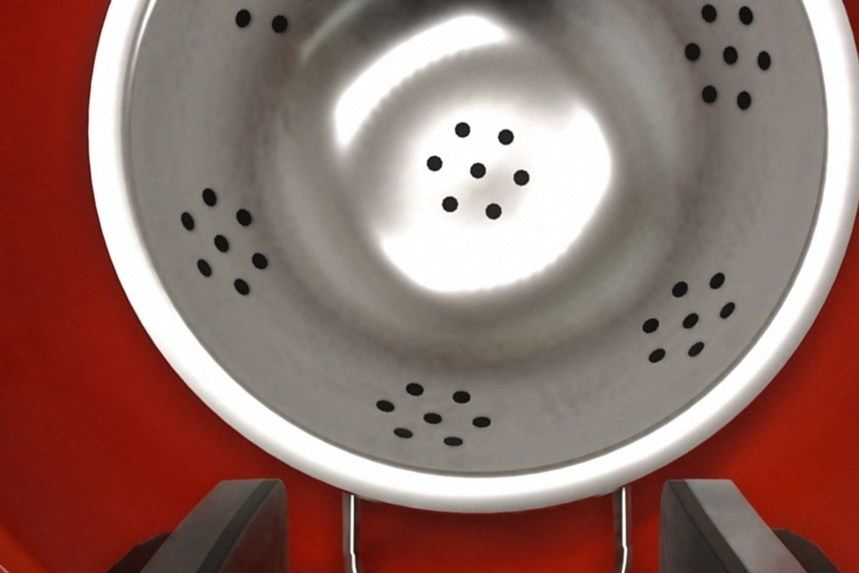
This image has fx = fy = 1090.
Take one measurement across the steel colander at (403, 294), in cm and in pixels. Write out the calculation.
Actual size ≈ 8.9 cm
Edge pixels: (125, 294), (830, 294)
Size in pixels = 830 - 125 = 705 px
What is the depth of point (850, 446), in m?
0.150
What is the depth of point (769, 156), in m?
0.154
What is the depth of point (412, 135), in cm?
17.4
